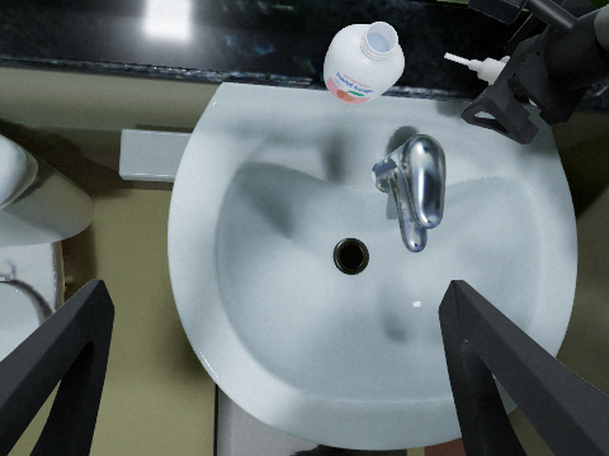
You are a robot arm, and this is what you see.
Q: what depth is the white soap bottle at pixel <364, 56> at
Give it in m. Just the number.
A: 0.455
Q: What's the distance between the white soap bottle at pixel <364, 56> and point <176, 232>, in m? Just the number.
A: 0.305
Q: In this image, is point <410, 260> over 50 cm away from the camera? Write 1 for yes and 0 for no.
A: 1
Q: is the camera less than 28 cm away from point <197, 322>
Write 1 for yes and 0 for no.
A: 0
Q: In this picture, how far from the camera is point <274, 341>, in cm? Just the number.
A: 62.7
